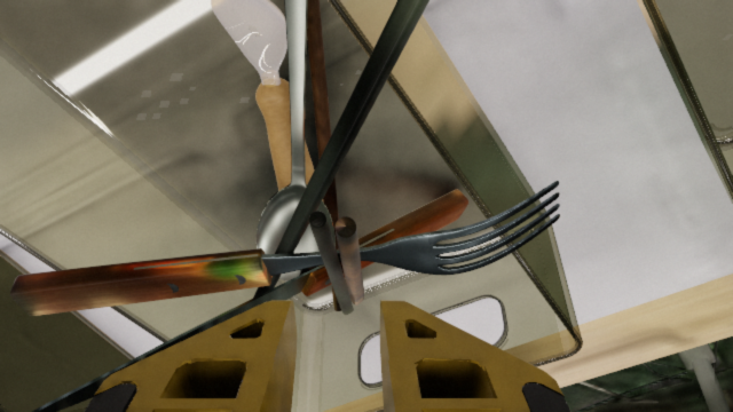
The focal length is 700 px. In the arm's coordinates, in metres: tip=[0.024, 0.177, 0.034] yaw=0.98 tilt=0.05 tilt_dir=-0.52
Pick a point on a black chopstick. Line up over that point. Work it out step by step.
Black chopstick: pixel (340, 137)
Going straight down, the gripper lands at: (340, 235)
Error right in the image ≈ -0.002 m
Error up in the image ≈ -0.023 m (measured in the arm's xy plane; from this camera angle, the point appears above the landing spot)
Image right, in the arm's axes = (cos(yaw), sin(yaw)) = (cos(0.98), sin(0.98)) = (0.557, 0.830)
Image up, in the arm's axes = (-sin(yaw), cos(yaw)) = (-0.830, 0.557)
Move = error right * image right + error up * image up = -0.002 * (0.557, 0.830) + (-0.023) * (-0.830, 0.557) = (0.018, -0.014) m
New position = tip + move = (0.024, 0.177) + (0.018, -0.014) = (0.042, 0.163) m
Distance to move = sqrt(0.018^2 + (-0.014)^2) = 0.023 m
Lined up to begin with (within 0.02 m)? 0.023 >= 0.02, so no
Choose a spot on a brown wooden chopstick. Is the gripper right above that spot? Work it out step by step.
Brown wooden chopstick: pixel (351, 246)
Going straight down, the gripper lands at: (340, 235)
Error right in the image ≈ 0.003 m
Error up in the image ≈ -0.013 m
Image right, in the arm's axes = (cos(yaw), sin(yaw)) = (cos(0.98), sin(0.98)) = (0.557, 0.830)
Image up, in the arm's axes = (-sin(yaw), cos(yaw)) = (-0.830, 0.557)
Move = error right * image right + error up * image up = 0.003 * (0.557, 0.830) + (-0.013) * (-0.830, 0.557) = (0.012, -0.005) m
New position = tip + move = (0.024, 0.177) + (0.012, -0.005) = (0.036, 0.172) m
Distance to move = sqrt(0.012^2 + (-0.005)^2) = 0.013 m
Lined up (within 0.02 m)? 0.013 < 0.02, so yes
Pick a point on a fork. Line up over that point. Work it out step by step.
Fork: pixel (242, 272)
Going straight down, the gripper lands at: (340, 235)
Error right in the image ≈ -0.037 m
Error up in the image ≈ -0.080 m
Image right, in the arm's axes = (cos(yaw), sin(yaw)) = (cos(0.98), sin(0.98)) = (0.557, 0.830)
Image up, in the arm's axes = (-sin(yaw), cos(yaw)) = (-0.830, 0.557)
Move = error right * image right + error up * image up = -0.037 * (0.557, 0.830) + (-0.080) * (-0.830, 0.557) = (0.046, -0.075) m
New position = tip + move = (0.024, 0.177) + (0.046, -0.075) = (0.070, 0.102) m
Distance to move = sqrt(0.046^2 + (-0.075)^2) = 0.088 m
Lined up to begin with (within 0.02 m)? 0.088 >= 0.02, so no
